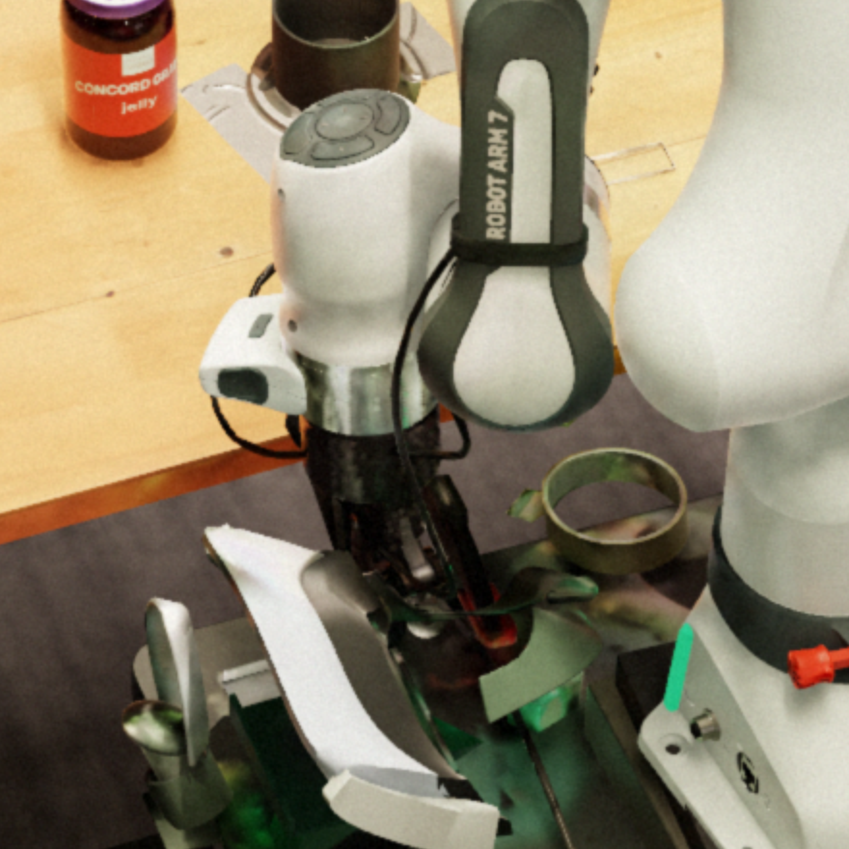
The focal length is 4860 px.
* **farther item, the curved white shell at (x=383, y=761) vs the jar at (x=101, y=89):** jar
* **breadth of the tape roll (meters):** 0.09
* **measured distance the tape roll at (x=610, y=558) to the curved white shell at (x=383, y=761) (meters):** 0.33
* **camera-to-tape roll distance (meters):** 2.77
